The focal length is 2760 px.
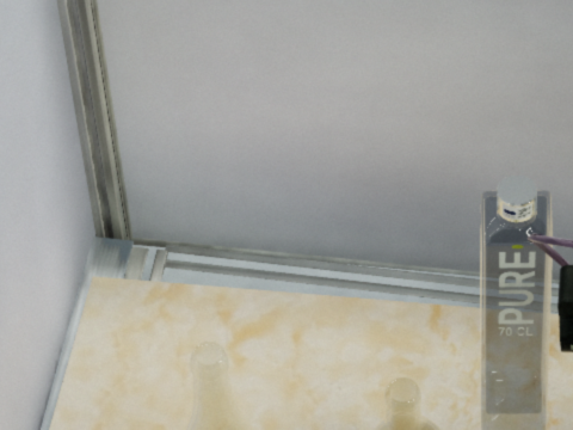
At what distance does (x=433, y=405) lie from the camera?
252.4 cm

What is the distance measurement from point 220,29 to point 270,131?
14.4cm

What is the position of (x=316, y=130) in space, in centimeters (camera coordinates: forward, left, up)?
(259.2, -2.9, 7.9)

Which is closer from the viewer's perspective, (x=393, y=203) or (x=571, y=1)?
(x=571, y=1)

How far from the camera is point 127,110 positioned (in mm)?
2609

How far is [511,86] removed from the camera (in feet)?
8.181

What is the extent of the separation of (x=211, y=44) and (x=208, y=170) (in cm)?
18.3

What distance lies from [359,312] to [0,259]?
403 millimetres

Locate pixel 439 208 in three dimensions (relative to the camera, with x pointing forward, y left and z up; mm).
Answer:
(2651, -147, 6)

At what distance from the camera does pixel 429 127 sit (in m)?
2.560

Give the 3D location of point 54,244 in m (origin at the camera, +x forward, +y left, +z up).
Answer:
(2.529, 0.213, -0.027)

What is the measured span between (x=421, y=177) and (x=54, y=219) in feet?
1.173

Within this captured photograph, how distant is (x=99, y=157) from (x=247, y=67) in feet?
0.575

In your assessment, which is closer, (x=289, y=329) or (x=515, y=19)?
(x=515, y=19)

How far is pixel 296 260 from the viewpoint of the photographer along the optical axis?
265.4 cm

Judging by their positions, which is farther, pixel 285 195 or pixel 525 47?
pixel 285 195

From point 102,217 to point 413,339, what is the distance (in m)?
0.330

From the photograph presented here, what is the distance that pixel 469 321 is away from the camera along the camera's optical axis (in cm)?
258.1

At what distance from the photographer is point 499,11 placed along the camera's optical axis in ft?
7.933

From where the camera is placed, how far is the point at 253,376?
2.554 metres

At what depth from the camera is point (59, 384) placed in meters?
2.568
